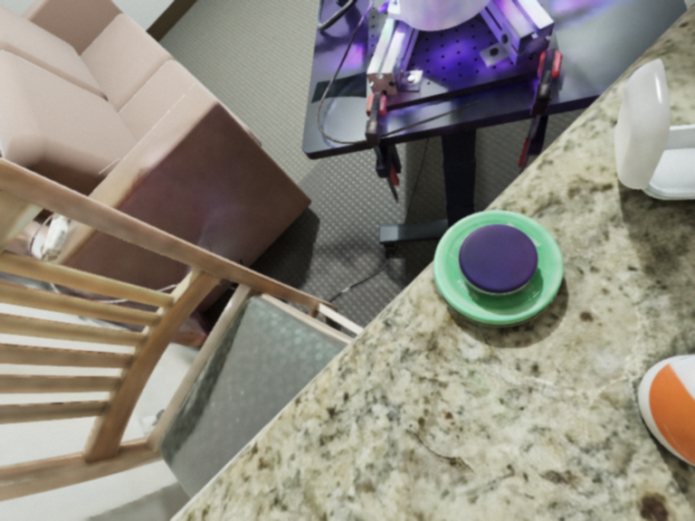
What's the range from the camera to the surface at (634, 11)? -> Looks like 45.1 cm.
When you look at this photo, can you tell me which of the two, the wooden chair seen at (268, 372) or the surface at (281, 219), is positioned farther away from the camera that took it? -> Looks like the surface at (281, 219).
distance the surface at (281, 219) and the wooden chair seen at (268, 372) -> That's roughly 81.3 cm.
Work out whether the surface at (100, 216) or the surface at (184, 519) is the more distant one. -> The surface at (100, 216) lies farther out.
The surface at (477, 520) nearer to the lens than the surface at (476, 112)? -> yes
Is the surface at (193, 329) at less than 50 cm from the camera? -> no
If you stretched a string from the surface at (476, 112) straight to the surface at (100, 216), how long would it be? -> Approximately 58.2 cm.
What distance separates the surface at (193, 329) from the surface at (477, 520)? -> Around 127.3 cm.
